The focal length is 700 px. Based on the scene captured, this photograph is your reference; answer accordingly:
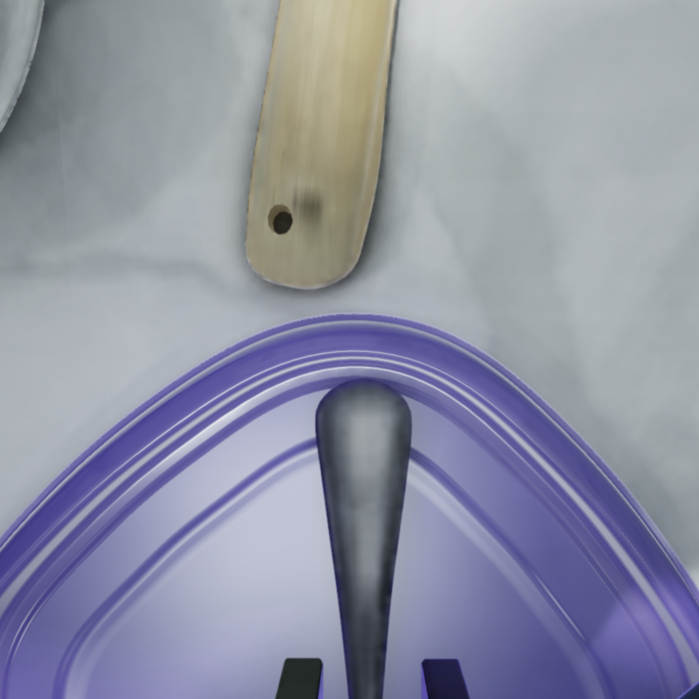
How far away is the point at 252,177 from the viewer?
0.519 ft

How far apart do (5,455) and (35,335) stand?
1.17 inches

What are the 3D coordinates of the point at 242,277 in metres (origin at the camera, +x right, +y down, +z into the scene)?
(-0.025, -0.017, 0.167)

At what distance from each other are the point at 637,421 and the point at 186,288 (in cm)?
11.3

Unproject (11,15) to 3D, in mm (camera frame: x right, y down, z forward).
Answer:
(-76, -75, 159)

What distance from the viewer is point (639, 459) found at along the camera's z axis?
16.6 centimetres

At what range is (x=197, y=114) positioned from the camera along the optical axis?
0.546ft

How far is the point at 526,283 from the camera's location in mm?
166

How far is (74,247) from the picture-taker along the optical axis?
168mm

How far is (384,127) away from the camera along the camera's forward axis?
0.543 feet

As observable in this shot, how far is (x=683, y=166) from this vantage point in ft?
0.539

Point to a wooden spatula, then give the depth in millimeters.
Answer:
(310, 113), 157 millimeters

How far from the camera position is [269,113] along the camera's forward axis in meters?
0.157

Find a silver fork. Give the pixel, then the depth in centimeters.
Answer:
[351,433], 16.1 centimeters

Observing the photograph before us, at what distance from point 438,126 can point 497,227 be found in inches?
1.09

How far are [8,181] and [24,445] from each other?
6.3cm
